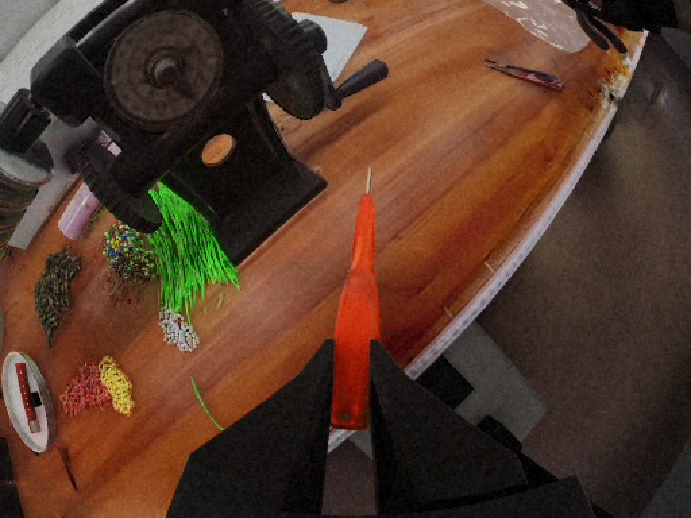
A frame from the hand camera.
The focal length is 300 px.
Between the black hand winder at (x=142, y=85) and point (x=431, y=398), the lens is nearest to point (x=431, y=398).
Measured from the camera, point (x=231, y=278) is 20 centimeters away.
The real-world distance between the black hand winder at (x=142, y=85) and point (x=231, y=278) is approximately 14 centimeters.
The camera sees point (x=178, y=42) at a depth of 8 centimeters.
